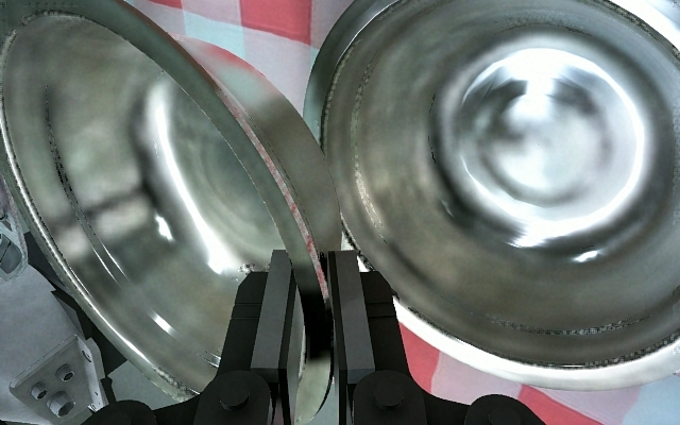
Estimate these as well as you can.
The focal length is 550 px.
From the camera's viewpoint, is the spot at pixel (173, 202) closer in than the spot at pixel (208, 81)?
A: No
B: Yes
A: No
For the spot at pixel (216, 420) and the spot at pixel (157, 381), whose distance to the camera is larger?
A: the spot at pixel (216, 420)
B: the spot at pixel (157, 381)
B: the spot at pixel (157, 381)
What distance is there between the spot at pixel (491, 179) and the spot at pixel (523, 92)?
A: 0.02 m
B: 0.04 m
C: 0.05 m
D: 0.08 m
B: 0.04 m
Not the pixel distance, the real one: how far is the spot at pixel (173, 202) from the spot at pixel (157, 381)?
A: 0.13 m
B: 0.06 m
B: 0.06 m
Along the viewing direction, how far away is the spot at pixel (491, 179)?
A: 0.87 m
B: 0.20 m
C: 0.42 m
B: 0.20 m
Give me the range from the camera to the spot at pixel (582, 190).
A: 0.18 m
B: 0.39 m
A: 0.18 m
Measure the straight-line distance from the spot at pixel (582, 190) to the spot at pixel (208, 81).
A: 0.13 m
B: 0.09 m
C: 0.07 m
A: 0.13 m
